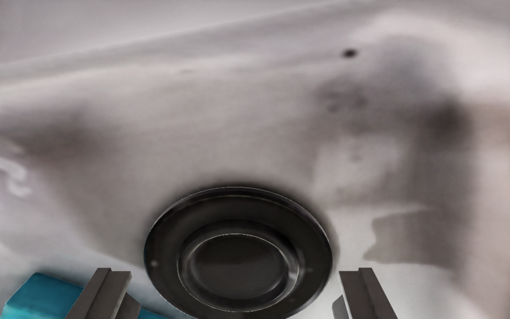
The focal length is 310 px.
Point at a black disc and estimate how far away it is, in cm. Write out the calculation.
Location: (246, 260)
Endpoints: (143, 252), (331, 252)
Size in the image = 331 - 143 = 188 px
Real size ≈ 7.9 cm
Depth = focal length * real size / size in the image = 310 * 7.9 / 188 = 13.0 cm
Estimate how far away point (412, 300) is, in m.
0.140
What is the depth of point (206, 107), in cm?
10.2
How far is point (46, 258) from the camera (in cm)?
13.9
